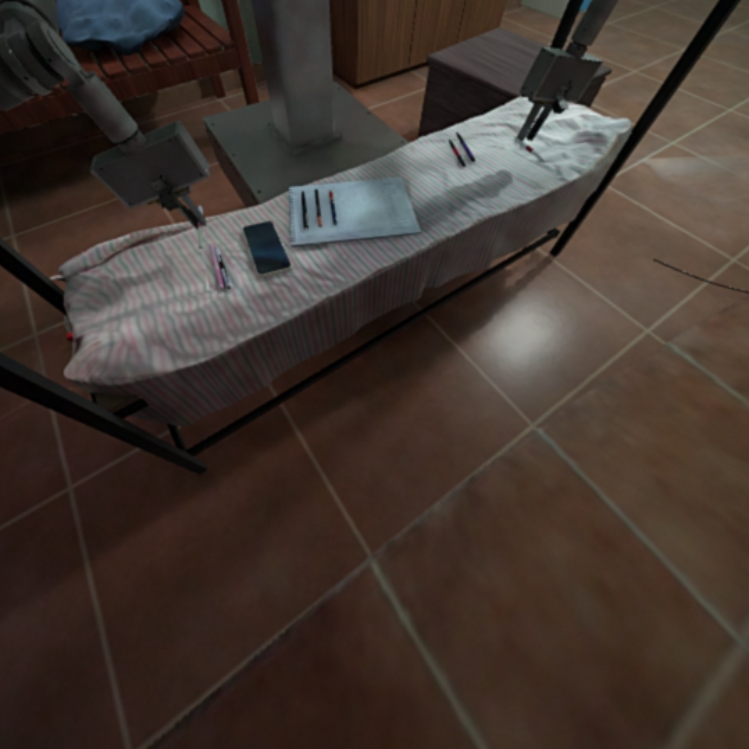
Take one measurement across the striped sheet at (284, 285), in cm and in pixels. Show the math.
Actual size ≈ 132.9 cm
Edges: (69, 361), (605, 173)
Size in the image = √((605 − 69)² + (361 − 173)²) = 568 px
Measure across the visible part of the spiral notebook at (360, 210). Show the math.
Actual size ≈ 30.0 cm
Edges: (290, 217), (411, 205)
Size in the image = √((411 − 290)² + (217 − 205)²) = 122 px
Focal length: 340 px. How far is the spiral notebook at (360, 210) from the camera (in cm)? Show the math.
Depth = focal length × actual size / size in the image = 340 × 30.0 / 122 = 83.6 cm
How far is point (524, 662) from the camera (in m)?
0.750
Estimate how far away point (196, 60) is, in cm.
142.8
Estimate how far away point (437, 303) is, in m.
1.134
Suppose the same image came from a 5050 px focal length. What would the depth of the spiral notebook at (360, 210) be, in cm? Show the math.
Depth = focal length × actual size / size in the image = 5050 × 30.0 / 122 = 1241.8 cm
